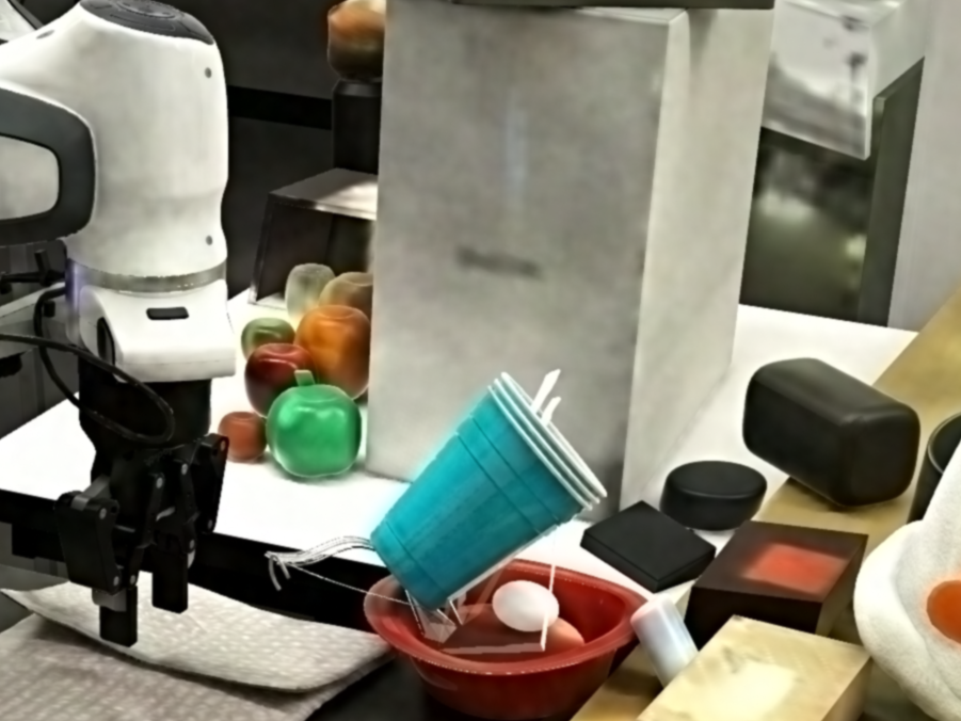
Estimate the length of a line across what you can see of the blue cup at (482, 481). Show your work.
True span ~ 13.3 cm
Edge pixels: (375, 552), (559, 432)
Span in pixels = sqrt((559 - 375)**2 + (552 - 432)**2) = 220 px
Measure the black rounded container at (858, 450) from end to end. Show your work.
True span ~ 13.9 cm
Edge pixels: (746, 389), (913, 475)
Span in pixels = sqrt((913 - 746)**2 + (475 - 389)**2) = 188 px
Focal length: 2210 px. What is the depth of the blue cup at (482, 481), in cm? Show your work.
Distance = focal length * true span / span in pixels = 2210 * 13.3 / 220 = 133.6 cm
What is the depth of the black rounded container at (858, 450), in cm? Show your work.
Distance = focal length * true span / span in pixels = 2210 * 13.9 / 188 = 163.4 cm
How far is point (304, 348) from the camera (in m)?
1.99
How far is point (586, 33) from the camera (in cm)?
163.5
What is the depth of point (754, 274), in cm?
308.7
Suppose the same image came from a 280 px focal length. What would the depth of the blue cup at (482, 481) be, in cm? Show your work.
Distance = focal length * true span / span in pixels = 280 * 13.3 / 220 = 16.9 cm
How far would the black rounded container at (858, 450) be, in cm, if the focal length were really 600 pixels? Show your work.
Distance = focal length * true span / span in pixels = 600 * 13.9 / 188 = 44.4 cm
